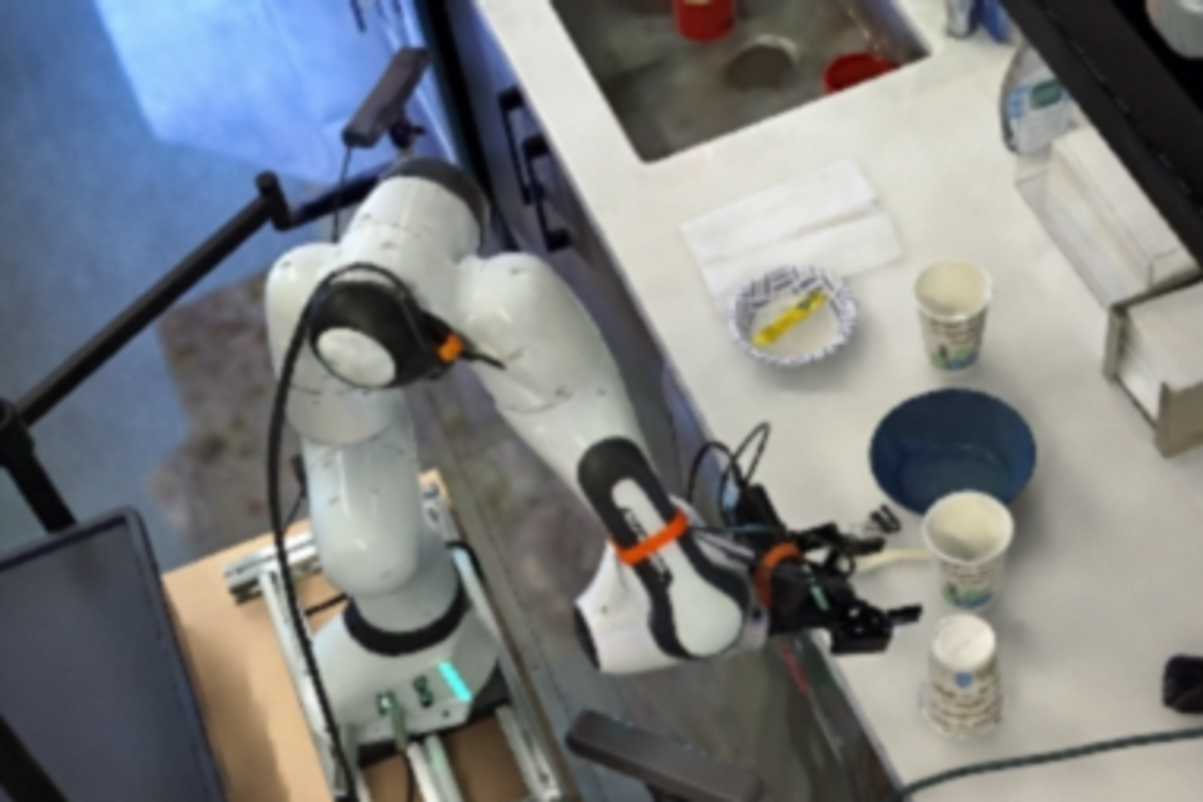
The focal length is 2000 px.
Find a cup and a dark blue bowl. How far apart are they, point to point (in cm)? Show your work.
Cup: at (986, 547), depth ≈ 208.2 cm
Dark blue bowl: at (980, 430), depth ≈ 218.2 cm
Difference in the image plane ≈ 12.9 cm
Depth difference = 218.2 - 208.2 = 10.0 cm
Straight-line distance = √(difference in the image plane² + depth difference²) = √(12.9² + 10.0²) = 16.3 cm
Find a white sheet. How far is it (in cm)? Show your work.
Pixel: (819, 238)
Edge pixels: (704, 273), (877, 206)
Size in the image = √((877 - 704)² + (273 - 206)²) = 186 px
Actual size ≈ 23.0 cm
Distance from the camera = focal length × actual size / size in the image = 2000 × 23.0 / 186 = 247.3 cm
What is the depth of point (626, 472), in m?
1.714
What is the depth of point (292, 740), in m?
2.265
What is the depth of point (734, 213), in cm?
245.5
